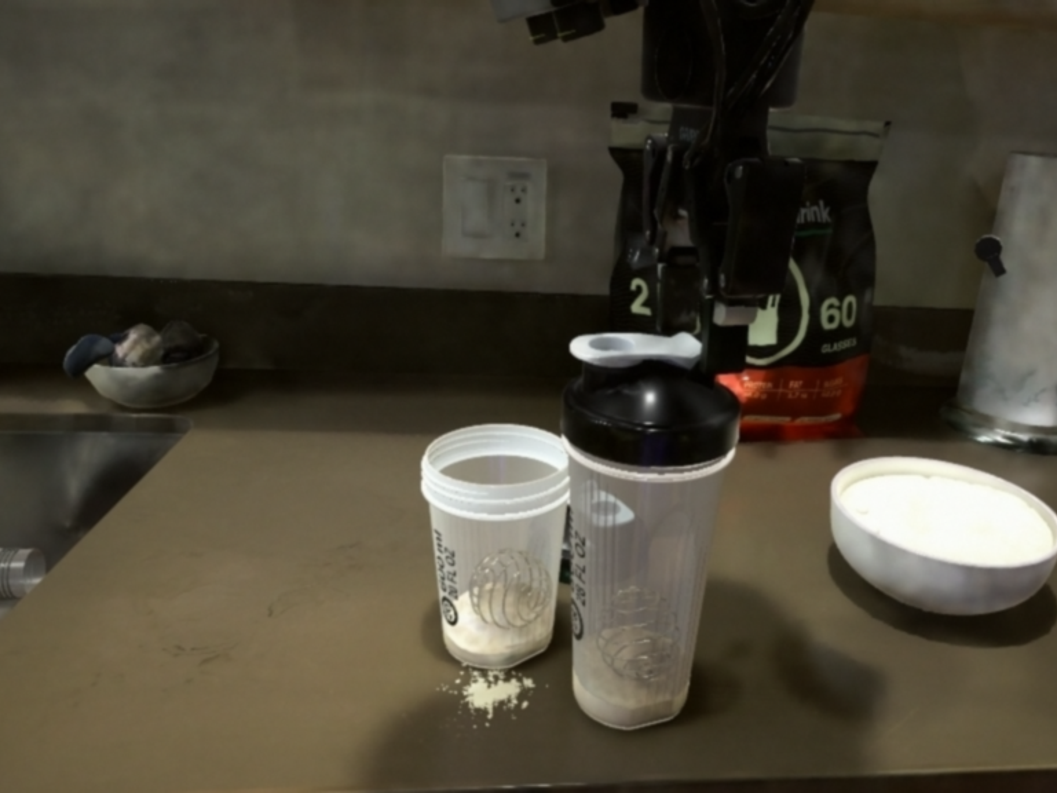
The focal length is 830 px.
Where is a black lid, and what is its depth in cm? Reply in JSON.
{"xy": [614, 408], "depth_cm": 40.6}
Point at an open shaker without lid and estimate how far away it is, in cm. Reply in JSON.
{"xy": [498, 574], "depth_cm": 48.5}
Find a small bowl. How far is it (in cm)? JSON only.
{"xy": [119, 383], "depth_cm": 81.2}
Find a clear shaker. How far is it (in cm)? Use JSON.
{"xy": [661, 589], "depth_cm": 44.0}
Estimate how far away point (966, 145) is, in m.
0.984
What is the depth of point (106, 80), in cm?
85.9
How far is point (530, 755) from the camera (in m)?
0.454
